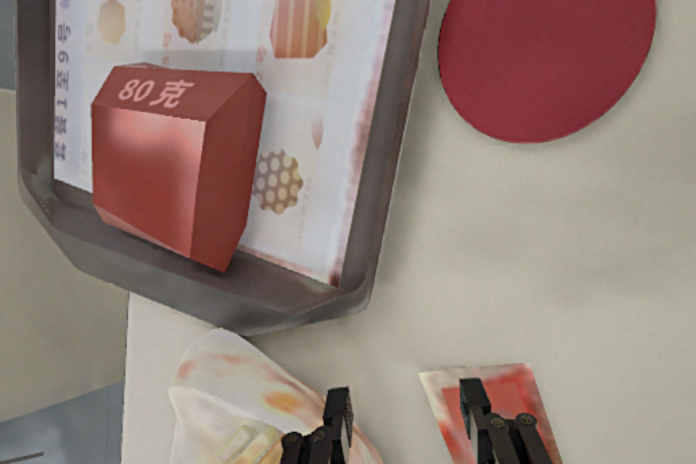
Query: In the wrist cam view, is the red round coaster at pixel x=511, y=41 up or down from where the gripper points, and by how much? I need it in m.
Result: up by 0.142
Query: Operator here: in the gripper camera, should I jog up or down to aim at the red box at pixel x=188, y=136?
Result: up
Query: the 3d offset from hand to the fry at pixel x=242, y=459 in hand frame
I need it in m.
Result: left by 0.090, down by 0.073 and forward by 0.034
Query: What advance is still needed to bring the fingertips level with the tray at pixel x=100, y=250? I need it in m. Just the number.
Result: 0.131
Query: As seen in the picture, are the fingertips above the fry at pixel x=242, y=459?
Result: yes
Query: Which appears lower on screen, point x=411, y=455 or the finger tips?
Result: point x=411, y=455
